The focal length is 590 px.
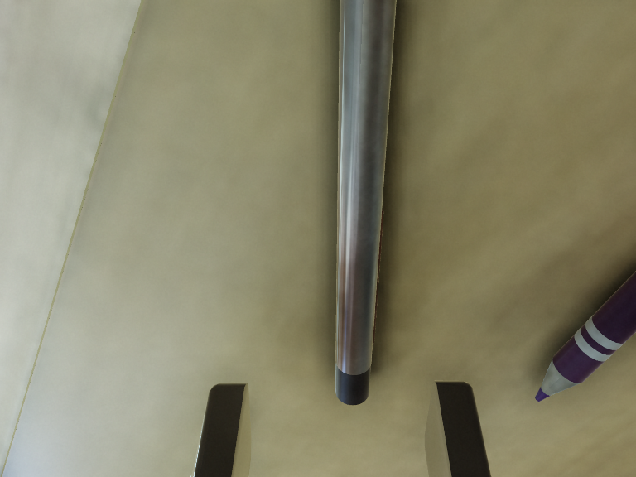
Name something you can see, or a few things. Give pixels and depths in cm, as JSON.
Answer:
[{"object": "pen", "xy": [353, 385], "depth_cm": 12.7}]

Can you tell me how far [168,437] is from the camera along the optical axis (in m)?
0.15

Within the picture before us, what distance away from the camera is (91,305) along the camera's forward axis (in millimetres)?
124

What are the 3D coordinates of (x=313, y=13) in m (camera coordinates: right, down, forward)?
(-0.001, -0.033, 0.086)

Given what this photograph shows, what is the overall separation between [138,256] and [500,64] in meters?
0.07

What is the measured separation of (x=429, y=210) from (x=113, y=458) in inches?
4.44

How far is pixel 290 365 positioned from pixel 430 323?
33mm

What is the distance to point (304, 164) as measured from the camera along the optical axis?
0.10m

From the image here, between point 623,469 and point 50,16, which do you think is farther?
point 623,469

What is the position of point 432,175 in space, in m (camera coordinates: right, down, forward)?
(0.020, -0.011, 0.103)

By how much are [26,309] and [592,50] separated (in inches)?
4.66

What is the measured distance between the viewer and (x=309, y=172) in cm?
10.3

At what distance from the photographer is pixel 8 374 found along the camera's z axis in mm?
140

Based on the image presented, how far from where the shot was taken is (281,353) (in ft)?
0.43

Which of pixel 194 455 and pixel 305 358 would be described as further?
pixel 194 455

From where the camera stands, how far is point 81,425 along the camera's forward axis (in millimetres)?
151

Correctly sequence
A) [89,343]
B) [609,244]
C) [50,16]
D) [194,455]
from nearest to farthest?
[50,16], [609,244], [89,343], [194,455]

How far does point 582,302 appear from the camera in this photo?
0.397 ft
